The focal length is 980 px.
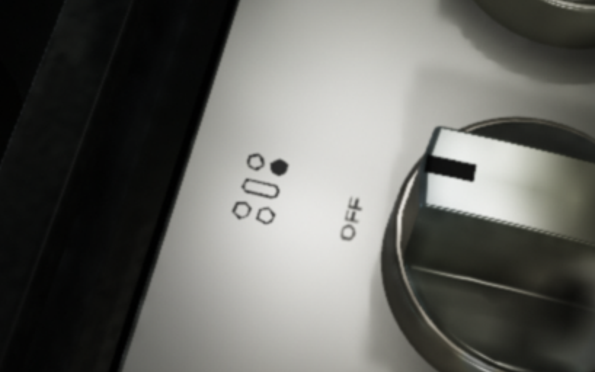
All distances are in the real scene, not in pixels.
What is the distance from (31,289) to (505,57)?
0.107m

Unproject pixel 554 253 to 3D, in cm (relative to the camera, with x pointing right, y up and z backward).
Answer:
(4.1, -1.1, -15.2)

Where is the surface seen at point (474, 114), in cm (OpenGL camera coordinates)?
(3.7, 1.5, -20.1)

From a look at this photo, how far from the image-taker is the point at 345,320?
0.599 feet

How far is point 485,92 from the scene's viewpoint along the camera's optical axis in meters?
0.203

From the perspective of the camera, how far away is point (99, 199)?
0.210 m

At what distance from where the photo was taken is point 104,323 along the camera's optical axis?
187 mm

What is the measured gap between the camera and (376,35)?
207 millimetres

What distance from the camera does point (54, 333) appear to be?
19.8cm

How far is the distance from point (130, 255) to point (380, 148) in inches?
2.12

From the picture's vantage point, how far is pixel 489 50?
0.678 feet

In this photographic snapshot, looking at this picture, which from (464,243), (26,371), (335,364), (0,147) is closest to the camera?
(464,243)

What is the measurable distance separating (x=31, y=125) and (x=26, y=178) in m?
0.011

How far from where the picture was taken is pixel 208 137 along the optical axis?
19.6 cm

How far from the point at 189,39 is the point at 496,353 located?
96 millimetres

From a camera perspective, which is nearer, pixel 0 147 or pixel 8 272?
pixel 8 272

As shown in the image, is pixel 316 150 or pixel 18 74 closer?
pixel 316 150
